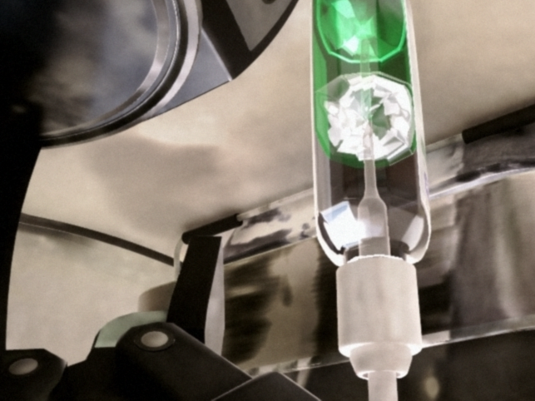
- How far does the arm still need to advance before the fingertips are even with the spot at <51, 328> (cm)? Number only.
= 28.3
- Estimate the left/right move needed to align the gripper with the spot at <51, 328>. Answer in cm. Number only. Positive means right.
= -18.4
